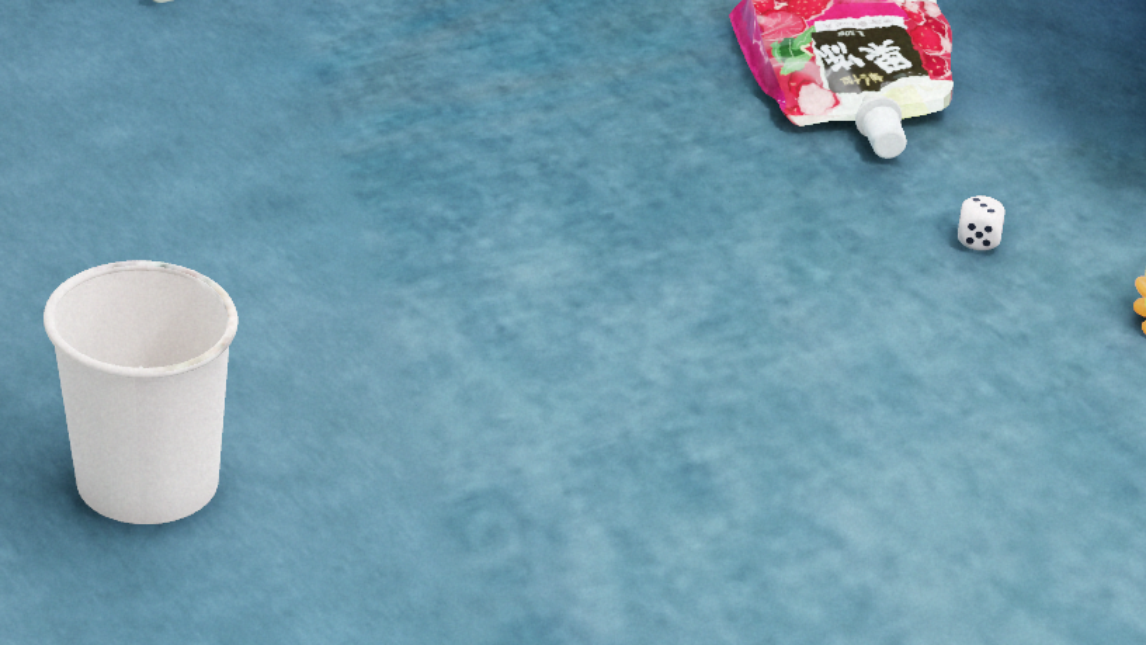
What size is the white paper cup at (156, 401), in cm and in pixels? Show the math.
Physical size ≈ 9.7 cm
Endpoints: (128, 261), (180, 518)
Size in pixels = √((180 - 128)² + (518 - 261)²) = 262 px
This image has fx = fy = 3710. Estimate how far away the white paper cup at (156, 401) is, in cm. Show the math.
Depth = focal length × physical size / size in pixels = 3710 × 9.7 / 262 = 137.4 cm
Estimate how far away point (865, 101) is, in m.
1.622
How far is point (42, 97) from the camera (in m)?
1.607
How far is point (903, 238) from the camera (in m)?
1.565
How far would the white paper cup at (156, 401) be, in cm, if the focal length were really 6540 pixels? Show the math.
Depth = focal length × physical size / size in pixels = 6540 × 9.7 / 262 = 242.1 cm
